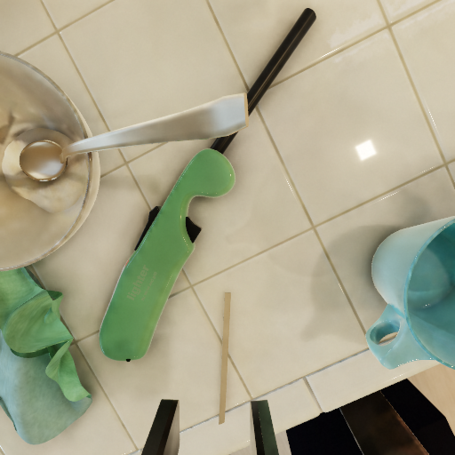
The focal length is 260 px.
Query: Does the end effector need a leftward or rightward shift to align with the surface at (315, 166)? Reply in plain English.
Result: To center on the surface at (315, 166), the arm must translate right.
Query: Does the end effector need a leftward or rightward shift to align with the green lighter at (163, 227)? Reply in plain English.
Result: To center on the green lighter at (163, 227), the arm must translate left.
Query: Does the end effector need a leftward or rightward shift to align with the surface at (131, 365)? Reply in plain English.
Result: To center on the surface at (131, 365), the arm must translate left.
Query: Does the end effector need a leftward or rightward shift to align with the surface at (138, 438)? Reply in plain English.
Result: To center on the surface at (138, 438), the arm must translate left.
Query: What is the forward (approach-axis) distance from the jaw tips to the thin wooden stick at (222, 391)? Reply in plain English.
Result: The forward distance from the fingertips along the approach axis to the thin wooden stick at (222, 391) is 11.0 centimetres.
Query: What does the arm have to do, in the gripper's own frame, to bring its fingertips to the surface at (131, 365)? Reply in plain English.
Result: The TCP reaches the surface at (131, 365) after a tool-frame translation of 7.7 centimetres to the left, 5.3 centimetres down and 11.3 centimetres forward.
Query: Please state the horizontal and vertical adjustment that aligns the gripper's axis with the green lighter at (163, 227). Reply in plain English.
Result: To line the gripper up with the green lighter at (163, 227) in its own frame, it should move 4.1 centimetres to the left and 6.8 centimetres up.
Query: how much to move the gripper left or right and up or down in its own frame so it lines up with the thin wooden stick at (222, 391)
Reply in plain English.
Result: To line the gripper up with the thin wooden stick at (222, 391) in its own frame, it should move 0.1 centimetres to the right and 7.4 centimetres down.
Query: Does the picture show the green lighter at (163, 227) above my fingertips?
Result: Yes.
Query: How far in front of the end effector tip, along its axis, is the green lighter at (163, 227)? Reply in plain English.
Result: The remaining forward travel before the fingers are even with the green lighter at (163, 227) is 9.2 centimetres.
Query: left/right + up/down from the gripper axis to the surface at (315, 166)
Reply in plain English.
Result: The in-plane displacement from the gripper axis to the surface at (315, 166) amounts to 7.5 centimetres to the right and 11.5 centimetres up.
